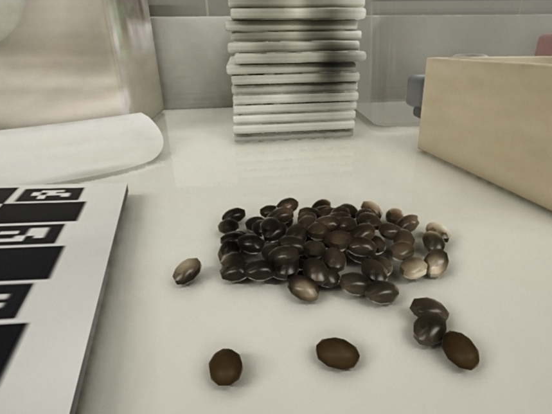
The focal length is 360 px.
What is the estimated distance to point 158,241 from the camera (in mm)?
154

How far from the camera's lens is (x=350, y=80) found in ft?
0.91

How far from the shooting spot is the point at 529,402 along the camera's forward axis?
0.263 ft

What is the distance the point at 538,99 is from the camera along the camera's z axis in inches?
6.14

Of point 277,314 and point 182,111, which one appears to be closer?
point 277,314

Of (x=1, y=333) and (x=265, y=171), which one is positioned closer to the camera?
(x=1, y=333)

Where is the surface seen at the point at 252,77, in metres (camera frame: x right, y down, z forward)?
(-0.017, -0.099, 0.270)

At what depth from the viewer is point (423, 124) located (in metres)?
0.25

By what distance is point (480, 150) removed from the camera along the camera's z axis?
0.646 feet

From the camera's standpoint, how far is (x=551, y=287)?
11.4 centimetres

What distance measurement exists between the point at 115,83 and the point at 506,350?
306 millimetres

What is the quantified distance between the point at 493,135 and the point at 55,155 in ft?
0.92

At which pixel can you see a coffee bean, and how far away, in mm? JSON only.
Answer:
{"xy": [454, 345], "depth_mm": 88}

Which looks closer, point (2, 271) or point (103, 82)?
point (2, 271)

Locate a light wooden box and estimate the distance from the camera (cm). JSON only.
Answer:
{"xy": [489, 124], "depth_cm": 18.7}

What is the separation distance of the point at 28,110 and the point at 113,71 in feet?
0.25

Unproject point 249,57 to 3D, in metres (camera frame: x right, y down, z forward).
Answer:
(-0.018, -0.110, 0.260)

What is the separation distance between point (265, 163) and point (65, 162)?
0.434 feet

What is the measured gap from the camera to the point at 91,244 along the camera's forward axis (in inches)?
5.36
